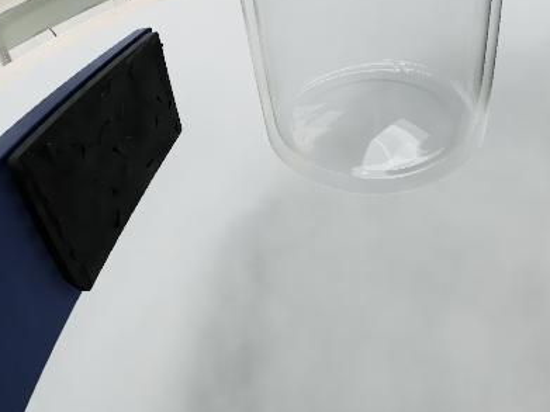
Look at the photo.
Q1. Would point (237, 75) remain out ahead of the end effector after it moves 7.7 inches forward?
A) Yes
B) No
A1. B)

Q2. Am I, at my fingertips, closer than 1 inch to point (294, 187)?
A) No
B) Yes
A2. A)

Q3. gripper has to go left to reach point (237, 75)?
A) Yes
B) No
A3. A)

